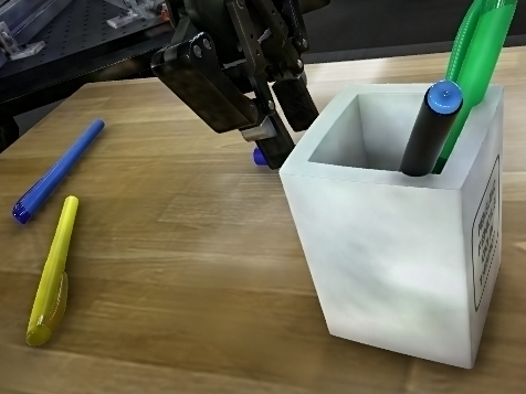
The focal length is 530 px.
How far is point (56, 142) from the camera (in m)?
0.49
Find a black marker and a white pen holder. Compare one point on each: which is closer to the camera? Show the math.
Black marker: pixel (433, 114), depth ≈ 13.9 cm
White pen holder: pixel (432, 259), depth ≈ 18.9 cm
Compare the depths: 13.9 < 18.9
Closer: black marker
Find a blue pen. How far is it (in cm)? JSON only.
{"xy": [86, 137], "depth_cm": 46.4}
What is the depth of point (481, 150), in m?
0.18
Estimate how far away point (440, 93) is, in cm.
13.7
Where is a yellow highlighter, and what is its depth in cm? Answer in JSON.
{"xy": [64, 232], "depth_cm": 35.8}
